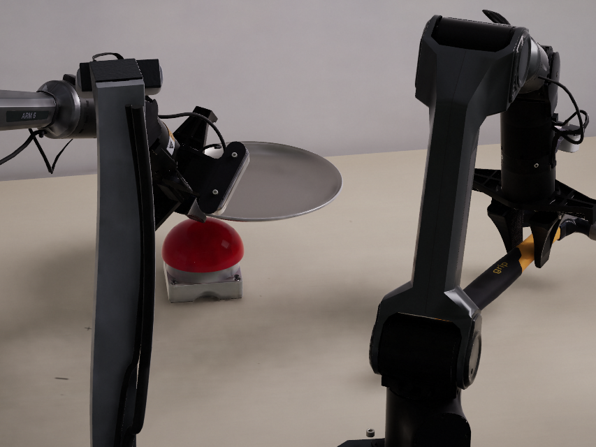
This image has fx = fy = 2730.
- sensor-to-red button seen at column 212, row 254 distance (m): 2.96
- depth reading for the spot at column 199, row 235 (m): 2.97
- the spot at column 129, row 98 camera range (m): 2.35
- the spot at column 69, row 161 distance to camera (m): 3.25
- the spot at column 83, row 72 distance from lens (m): 2.38
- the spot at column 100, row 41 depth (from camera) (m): 3.19
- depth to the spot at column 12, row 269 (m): 3.05
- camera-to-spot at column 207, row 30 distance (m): 3.20
